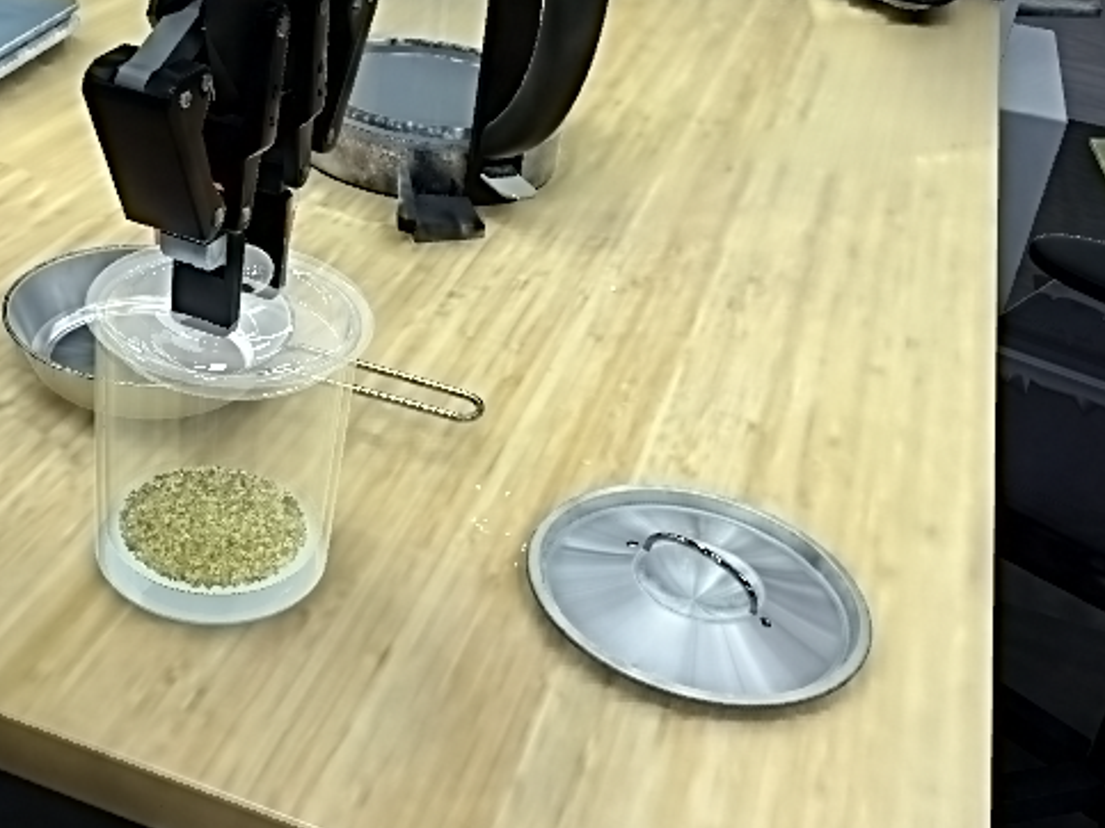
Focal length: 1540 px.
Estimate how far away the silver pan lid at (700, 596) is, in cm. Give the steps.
Real span ≈ 12.0 cm
Opposite edges: (531, 540), (869, 653)
Apparent span = √((869 - 531)² + (653 - 540)²) = 356 px
Depth = focal length · real span / apparent span = 1540 · 12.0 / 356 = 51.9 cm
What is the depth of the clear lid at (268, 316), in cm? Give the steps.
Real span ≈ 9.0 cm
Opposite edges: (84, 316), (372, 316)
Apparent span = 372 - 84 = 288 px
Depth = focal length · real span / apparent span = 1540 · 9.0 / 288 = 48.1 cm
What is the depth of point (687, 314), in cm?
74.5
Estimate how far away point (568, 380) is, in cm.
67.6
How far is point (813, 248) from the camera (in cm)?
83.0
